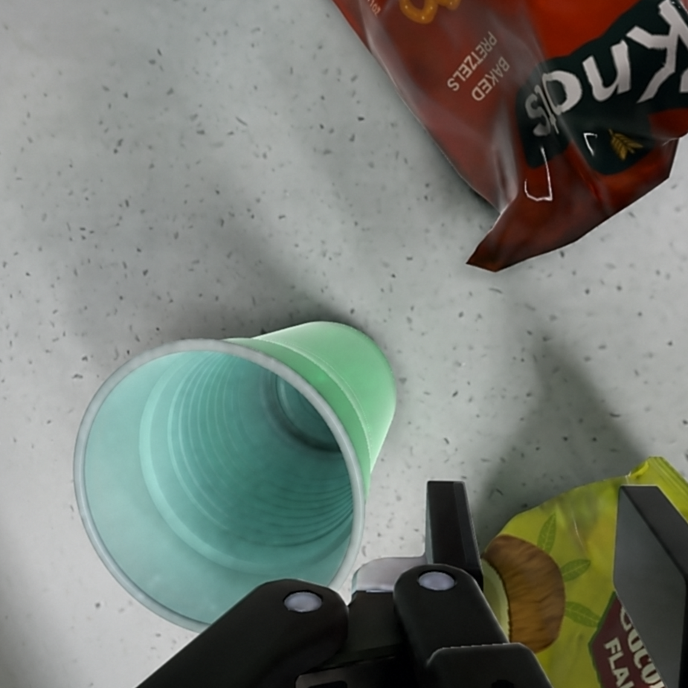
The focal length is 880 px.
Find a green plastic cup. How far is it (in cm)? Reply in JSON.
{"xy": [167, 439], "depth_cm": 30.8}
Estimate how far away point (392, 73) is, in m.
0.33
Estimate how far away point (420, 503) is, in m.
0.37
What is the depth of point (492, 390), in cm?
34.9
